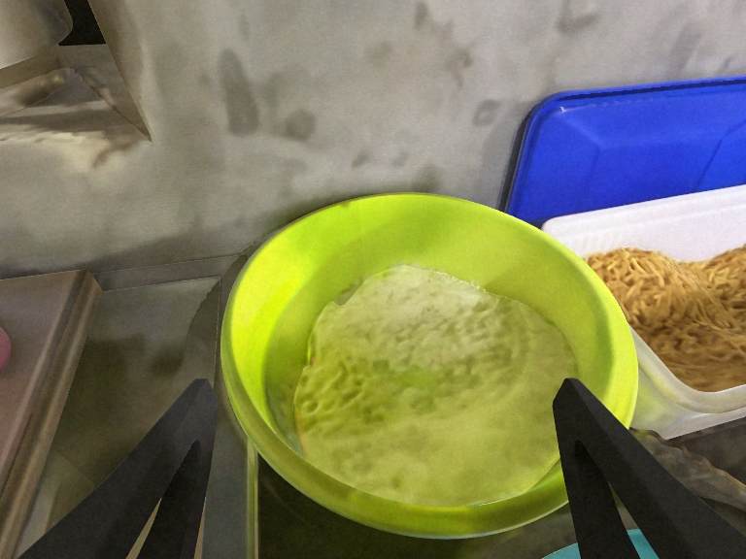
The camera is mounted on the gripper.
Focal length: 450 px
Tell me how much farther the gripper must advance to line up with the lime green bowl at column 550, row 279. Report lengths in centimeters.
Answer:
16.8
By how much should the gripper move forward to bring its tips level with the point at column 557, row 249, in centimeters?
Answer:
17.5
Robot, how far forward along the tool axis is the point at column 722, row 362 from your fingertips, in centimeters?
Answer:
12.2
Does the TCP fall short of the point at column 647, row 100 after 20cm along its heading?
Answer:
Yes
